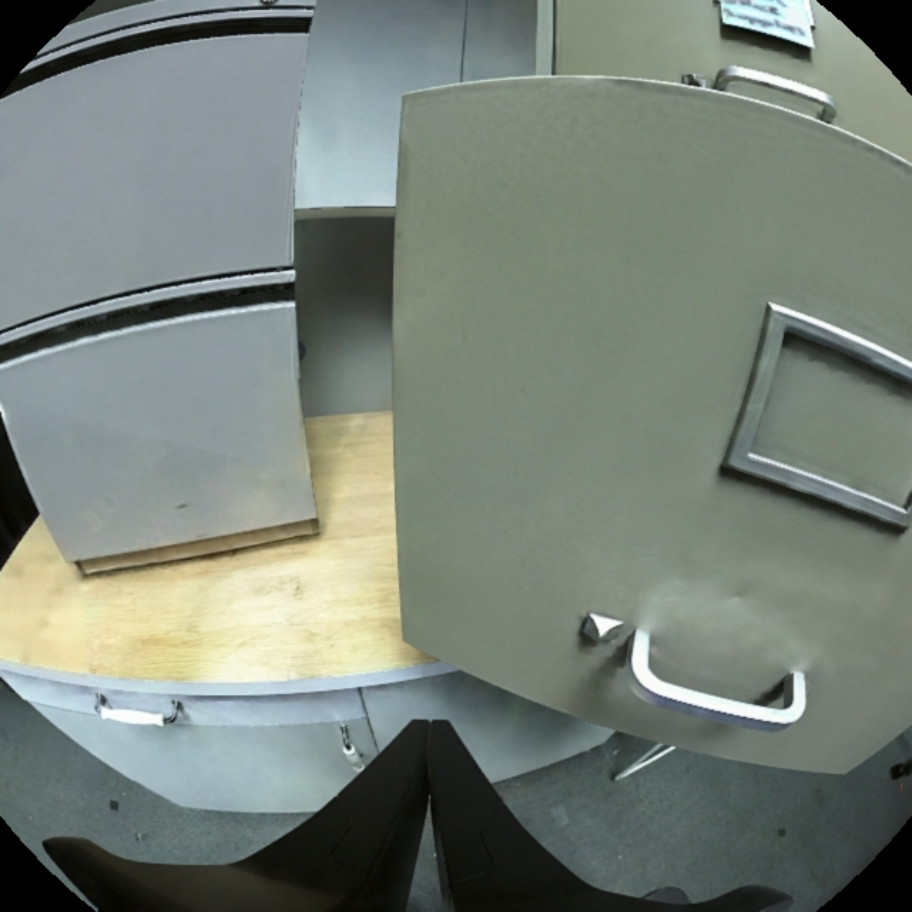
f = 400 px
how far is the hand from the point at [470, 97] at the finger tips
Use a full sentence. The gap between the jaw tips and the point at [470, 97] is about 7.4 inches.
how far is the hand from the point at [482, 456] at the finger tips
Use a full sentence. The gap between the jaw tips and the point at [482, 456] is about 4.1 inches.
how far is the hand from the point at [449, 299] at the finger tips
Use a full sentence. The gap between the jaw tips and the point at [449, 299] is about 5.3 inches.
